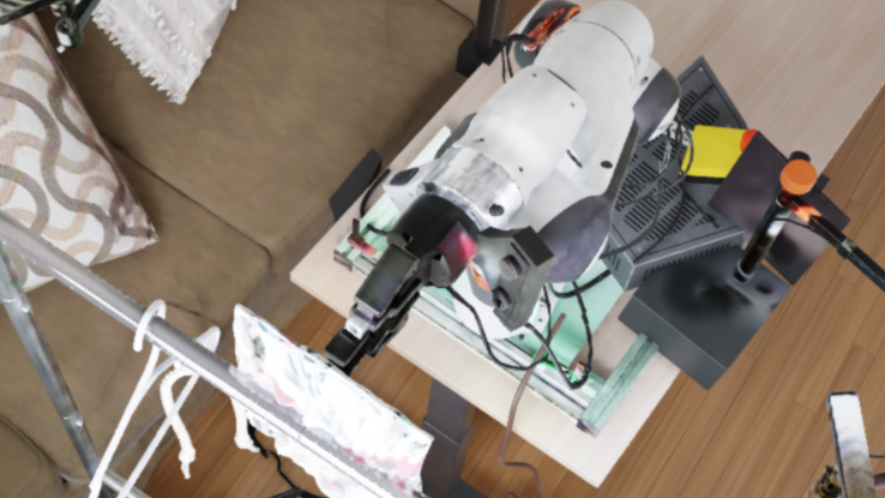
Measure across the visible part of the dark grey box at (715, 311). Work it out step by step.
Actual size: about 18.6 cm
Edge pixels: (660, 267), (750, 340)
Apparent size = sqrt((750 - 660)^2 + (340 - 267)^2) = 116 px
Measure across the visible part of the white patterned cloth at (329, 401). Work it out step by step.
Actual size: about 19.9 cm
Edge pixels: (233, 332), (421, 468)
Apparent size = sqrt((421 - 233)^2 + (468 - 332)^2) = 232 px
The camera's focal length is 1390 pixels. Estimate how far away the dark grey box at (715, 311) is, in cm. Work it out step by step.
Distance = focal length * actual size / apparent size = 1390 * 18.6 / 116 = 222.9 cm
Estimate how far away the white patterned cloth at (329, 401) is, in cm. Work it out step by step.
Distance = focal length * actual size / apparent size = 1390 * 19.9 / 232 = 119.2 cm
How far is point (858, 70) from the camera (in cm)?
265.2
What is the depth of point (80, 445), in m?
1.859
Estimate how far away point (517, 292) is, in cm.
122.7
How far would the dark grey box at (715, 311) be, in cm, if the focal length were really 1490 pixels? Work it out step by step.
Distance = focal length * actual size / apparent size = 1490 * 18.6 / 116 = 238.9 cm
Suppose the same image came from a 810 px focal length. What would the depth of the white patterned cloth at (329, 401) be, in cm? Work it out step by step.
Distance = focal length * actual size / apparent size = 810 * 19.9 / 232 = 69.5 cm
